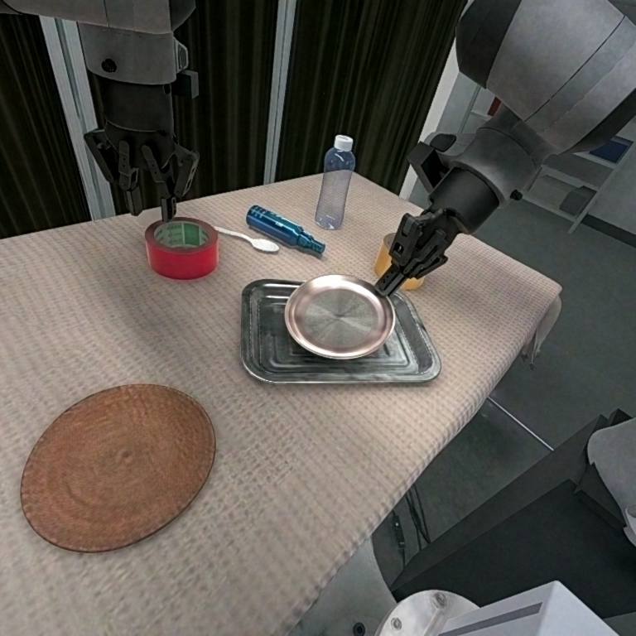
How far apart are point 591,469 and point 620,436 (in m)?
0.049

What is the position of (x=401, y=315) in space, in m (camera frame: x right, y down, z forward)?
(0.128, -0.003, 0.550)

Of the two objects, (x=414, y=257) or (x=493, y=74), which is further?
(x=414, y=257)

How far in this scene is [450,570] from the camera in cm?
62.9

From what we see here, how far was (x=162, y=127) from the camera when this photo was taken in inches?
16.32

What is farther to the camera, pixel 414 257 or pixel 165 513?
pixel 414 257

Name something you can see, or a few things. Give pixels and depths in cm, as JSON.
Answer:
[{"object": "red tape", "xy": [195, 259], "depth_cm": 50.8}, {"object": "translucent bottle", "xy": [335, 196], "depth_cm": 66.6}, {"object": "blue bottle", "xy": [261, 214], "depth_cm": 63.5}, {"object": "round metal plate", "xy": [331, 301], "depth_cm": 48.4}, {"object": "brown round woven coaster", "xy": [127, 491], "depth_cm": 30.6}]

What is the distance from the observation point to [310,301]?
48.2cm

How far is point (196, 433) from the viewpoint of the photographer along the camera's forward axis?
1.164ft

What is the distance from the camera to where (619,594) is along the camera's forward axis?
412 mm

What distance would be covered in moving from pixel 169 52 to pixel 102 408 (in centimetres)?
37.4

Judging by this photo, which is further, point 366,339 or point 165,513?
point 366,339

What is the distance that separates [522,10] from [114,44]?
1.199 ft

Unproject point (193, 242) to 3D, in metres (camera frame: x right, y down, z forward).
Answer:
(-0.202, -0.123, 0.581)

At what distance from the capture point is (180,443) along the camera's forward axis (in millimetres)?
345

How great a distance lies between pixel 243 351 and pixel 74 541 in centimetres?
22.3

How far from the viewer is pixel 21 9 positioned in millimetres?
264

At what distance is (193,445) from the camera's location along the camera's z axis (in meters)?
0.345
